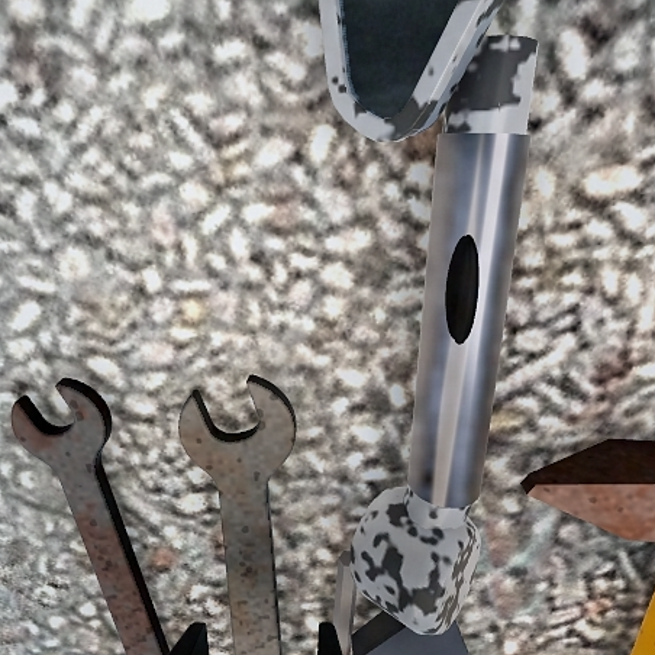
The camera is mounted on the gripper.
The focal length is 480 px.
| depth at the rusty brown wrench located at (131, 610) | 5.1 in |
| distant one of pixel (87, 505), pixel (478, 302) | pixel (87, 505) |
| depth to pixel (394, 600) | 3.9 in |
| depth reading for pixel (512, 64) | 2.8 in |
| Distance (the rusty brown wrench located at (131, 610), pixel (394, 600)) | 2.9 in |
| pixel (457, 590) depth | 4.1 in |
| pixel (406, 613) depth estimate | 3.9 in |
